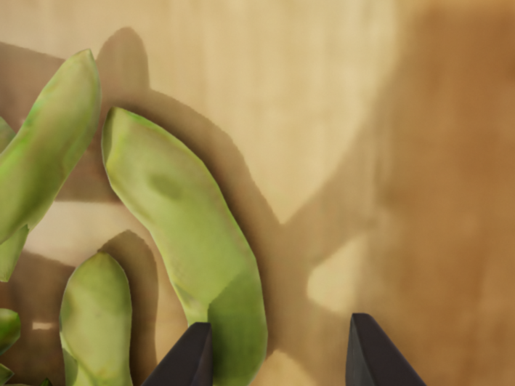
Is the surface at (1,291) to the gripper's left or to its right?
Left.

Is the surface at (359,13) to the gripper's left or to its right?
Right.

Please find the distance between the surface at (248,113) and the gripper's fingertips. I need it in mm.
40 mm.

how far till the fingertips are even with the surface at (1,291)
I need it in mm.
15 mm.

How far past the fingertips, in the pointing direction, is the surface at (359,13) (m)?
0.023 m.

